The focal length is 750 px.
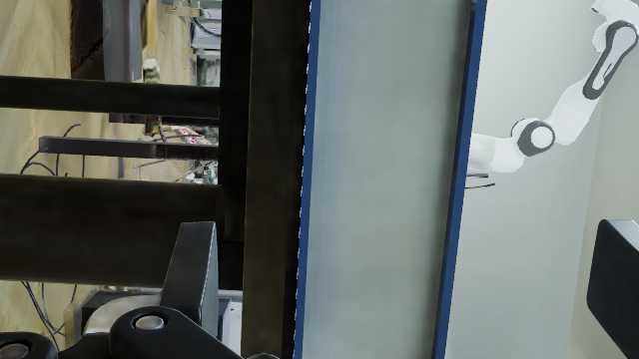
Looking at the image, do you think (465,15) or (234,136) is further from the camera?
(234,136)

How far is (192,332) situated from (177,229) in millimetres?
153

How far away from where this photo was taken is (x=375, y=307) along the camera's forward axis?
0.215 meters

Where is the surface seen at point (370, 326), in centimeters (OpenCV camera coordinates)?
(1.5, 4.3, 21.7)

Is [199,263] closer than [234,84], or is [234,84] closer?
[199,263]

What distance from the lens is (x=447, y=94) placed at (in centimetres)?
19.4

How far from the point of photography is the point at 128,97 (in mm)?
877

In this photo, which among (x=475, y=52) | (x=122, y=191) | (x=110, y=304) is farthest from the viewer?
(x=122, y=191)

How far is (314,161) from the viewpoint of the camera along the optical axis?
200 millimetres

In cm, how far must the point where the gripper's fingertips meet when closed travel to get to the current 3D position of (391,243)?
3.6

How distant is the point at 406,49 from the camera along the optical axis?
190 millimetres

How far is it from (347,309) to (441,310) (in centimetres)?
2.7

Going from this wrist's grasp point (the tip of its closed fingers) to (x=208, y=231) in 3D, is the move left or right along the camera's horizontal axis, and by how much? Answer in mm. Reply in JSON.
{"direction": "left", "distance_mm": 40}

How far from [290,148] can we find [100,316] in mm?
128

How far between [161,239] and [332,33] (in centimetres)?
10.8

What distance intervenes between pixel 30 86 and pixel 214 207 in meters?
0.695

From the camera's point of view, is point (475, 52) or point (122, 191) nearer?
point (475, 52)

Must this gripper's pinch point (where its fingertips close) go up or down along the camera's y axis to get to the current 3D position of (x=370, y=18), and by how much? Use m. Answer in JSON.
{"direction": "up", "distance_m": 0.054}

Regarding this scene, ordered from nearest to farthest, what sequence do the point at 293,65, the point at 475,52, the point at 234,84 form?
the point at 475,52, the point at 293,65, the point at 234,84

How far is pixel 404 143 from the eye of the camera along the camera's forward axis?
0.651 feet

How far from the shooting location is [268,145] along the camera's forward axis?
0.246m

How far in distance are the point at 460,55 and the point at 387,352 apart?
8.9cm

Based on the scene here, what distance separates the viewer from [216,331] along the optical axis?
15.1cm

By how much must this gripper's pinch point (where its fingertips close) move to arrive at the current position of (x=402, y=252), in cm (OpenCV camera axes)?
(0.5, 0.7, 3.6)

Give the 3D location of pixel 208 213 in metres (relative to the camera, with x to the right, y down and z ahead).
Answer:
(-0.039, 0.012, 0.262)

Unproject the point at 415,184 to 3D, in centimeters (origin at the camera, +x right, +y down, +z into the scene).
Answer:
(2.6, 0.1, 20.2)

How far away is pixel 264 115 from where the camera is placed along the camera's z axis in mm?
244
